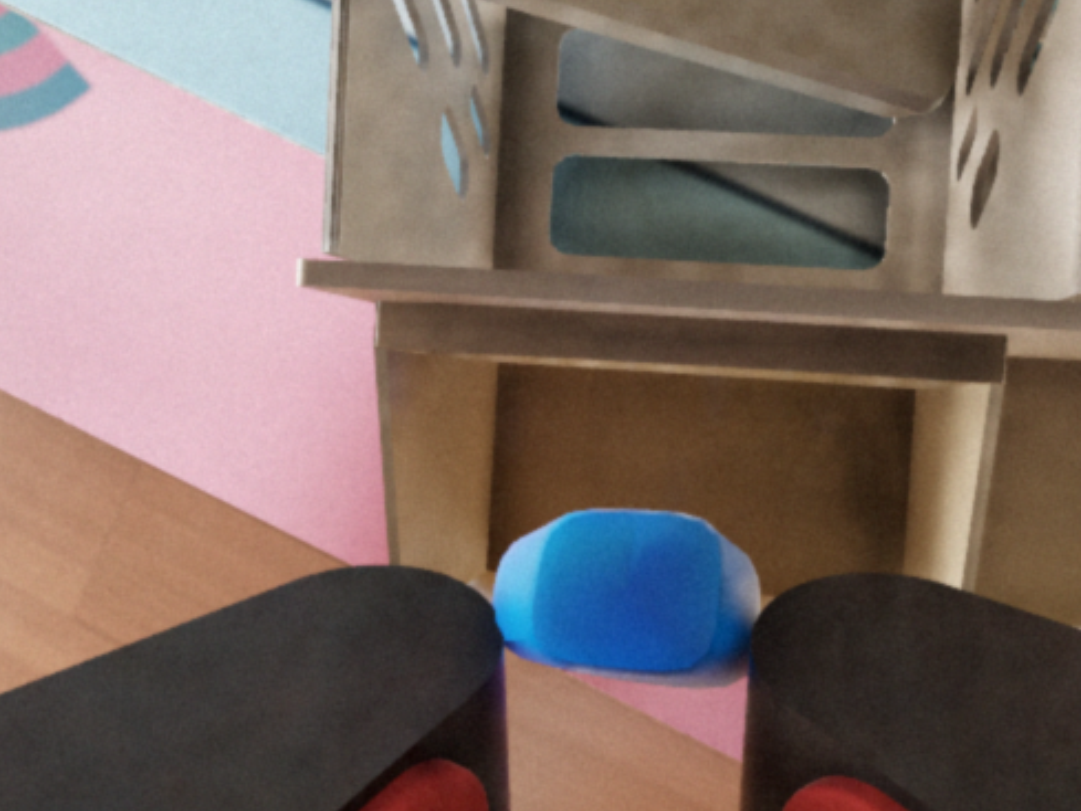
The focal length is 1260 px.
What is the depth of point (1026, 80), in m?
0.168
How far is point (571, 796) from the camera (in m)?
1.013
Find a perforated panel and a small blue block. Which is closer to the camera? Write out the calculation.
Perforated panel: at (390, 133), depth ≈ 16.4 cm
Small blue block: at (564, 593), depth ≈ 10.0 cm
Compare the depths: 10.0 < 16.4
Answer: small blue block
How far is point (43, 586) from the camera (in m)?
1.079
